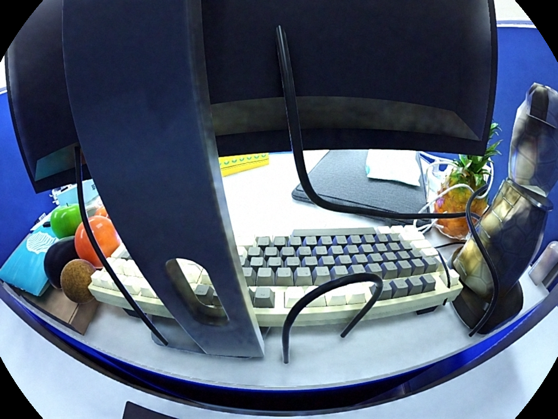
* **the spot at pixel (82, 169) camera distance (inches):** 6.5
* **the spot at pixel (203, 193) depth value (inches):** 3.0
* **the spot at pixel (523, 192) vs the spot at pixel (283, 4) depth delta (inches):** 1.2
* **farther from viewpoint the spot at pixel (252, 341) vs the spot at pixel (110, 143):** spot at pixel (252, 341)
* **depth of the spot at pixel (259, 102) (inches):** 4.9
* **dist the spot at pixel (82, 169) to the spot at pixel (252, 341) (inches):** 9.6
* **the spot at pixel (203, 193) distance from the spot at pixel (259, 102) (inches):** 3.1
